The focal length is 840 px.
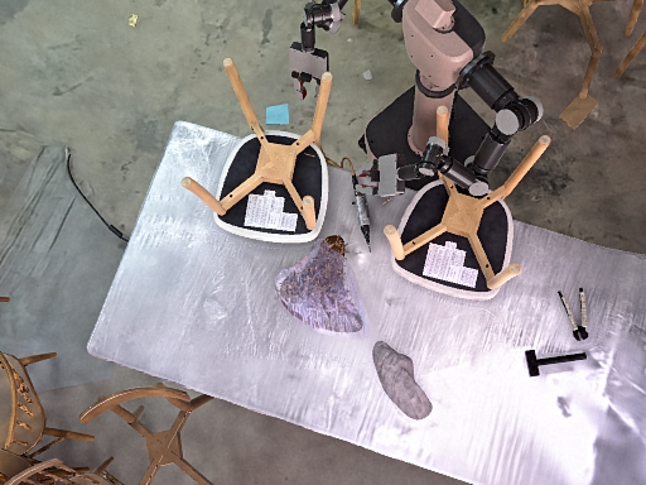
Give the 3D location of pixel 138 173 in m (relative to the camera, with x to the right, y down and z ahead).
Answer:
(-0.920, -0.342, 4.176)

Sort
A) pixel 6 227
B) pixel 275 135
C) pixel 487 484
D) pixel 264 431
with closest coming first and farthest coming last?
pixel 487 484 → pixel 275 135 → pixel 264 431 → pixel 6 227

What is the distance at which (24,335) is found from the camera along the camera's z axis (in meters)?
4.000

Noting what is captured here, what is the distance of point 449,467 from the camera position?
3.006 meters

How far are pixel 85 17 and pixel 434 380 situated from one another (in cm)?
272.5

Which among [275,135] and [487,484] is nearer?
[487,484]

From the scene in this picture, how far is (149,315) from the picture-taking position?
126.85 inches

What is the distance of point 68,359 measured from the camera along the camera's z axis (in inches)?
155.75

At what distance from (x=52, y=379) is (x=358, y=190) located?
1806 millimetres

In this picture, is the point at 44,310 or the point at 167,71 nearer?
the point at 44,310

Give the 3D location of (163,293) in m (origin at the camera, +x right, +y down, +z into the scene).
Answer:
(-0.616, 0.197, 3.240)

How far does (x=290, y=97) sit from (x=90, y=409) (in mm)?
1887

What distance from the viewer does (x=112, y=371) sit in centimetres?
392.9

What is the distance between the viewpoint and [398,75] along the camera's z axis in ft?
13.845

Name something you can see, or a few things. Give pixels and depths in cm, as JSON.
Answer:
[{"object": "long pale handled cutters", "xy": [583, 325], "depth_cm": 308.2}, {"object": "black hammer", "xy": [531, 361], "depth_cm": 305.0}, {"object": "light wood chair", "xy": [283, 181], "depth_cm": 321.6}]

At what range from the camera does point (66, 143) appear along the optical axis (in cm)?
424.4

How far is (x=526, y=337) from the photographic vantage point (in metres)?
3.106

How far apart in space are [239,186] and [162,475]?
1451mm
